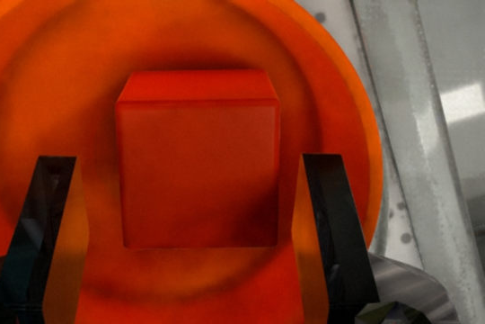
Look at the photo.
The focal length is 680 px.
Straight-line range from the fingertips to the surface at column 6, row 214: 4.9 cm.
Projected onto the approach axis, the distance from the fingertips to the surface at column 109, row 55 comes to 2.8 cm.
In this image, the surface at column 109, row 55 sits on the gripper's left.
